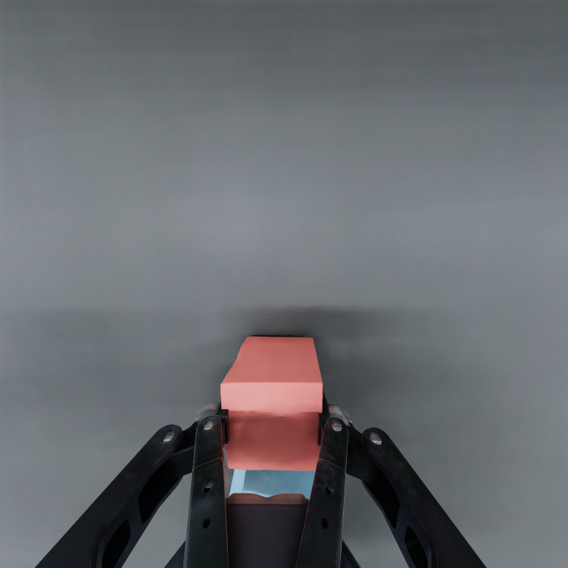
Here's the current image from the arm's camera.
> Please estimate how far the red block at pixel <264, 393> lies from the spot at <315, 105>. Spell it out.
one hundred ninety-six millimetres
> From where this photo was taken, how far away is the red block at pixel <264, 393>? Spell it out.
one hundred three millimetres
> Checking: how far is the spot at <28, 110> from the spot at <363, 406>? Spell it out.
three hundred sixty-seven millimetres
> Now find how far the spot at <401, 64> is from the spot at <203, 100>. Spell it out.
one hundred forty millimetres
